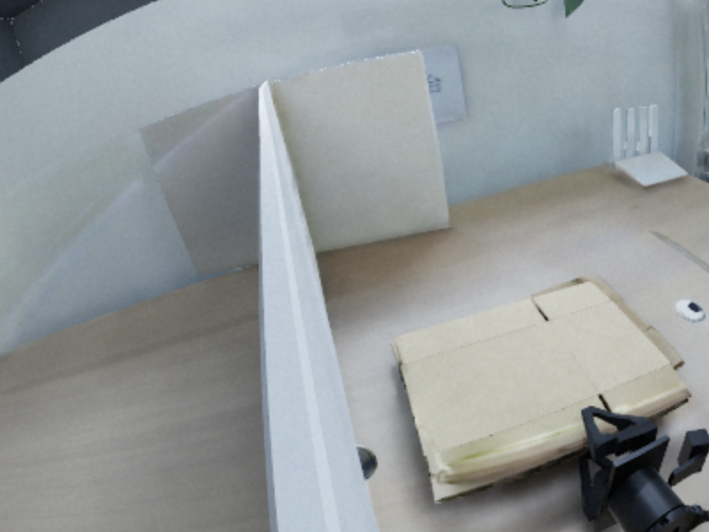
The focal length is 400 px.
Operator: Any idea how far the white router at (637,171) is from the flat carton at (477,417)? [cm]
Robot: The distance of the white router at (637,171) from the flat carton at (477,417) is about 93.8 cm.
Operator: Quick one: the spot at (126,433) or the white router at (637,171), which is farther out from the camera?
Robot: From the camera's viewpoint, the farther of the white router at (637,171) and the spot at (126,433) is the white router at (637,171).
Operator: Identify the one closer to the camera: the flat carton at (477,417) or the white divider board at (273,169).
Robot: Between the flat carton at (477,417) and the white divider board at (273,169), the one more in the foreground is the white divider board.
